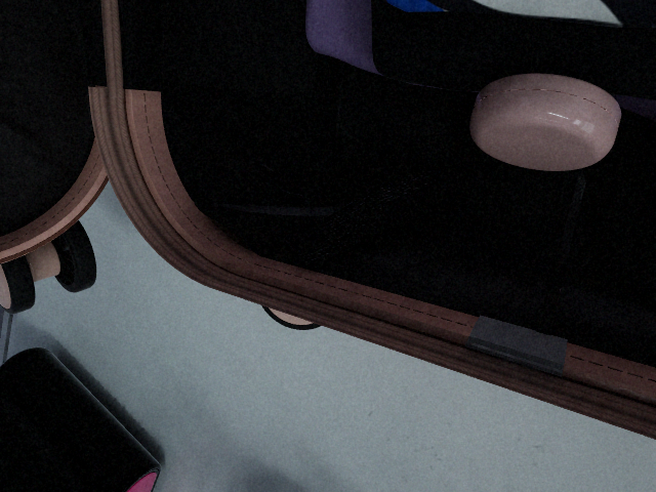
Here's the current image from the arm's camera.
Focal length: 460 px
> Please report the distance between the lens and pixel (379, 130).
about 25.9 centimetres
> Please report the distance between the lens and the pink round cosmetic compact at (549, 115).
about 17.1 centimetres
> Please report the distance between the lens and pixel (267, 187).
about 25.6 centimetres
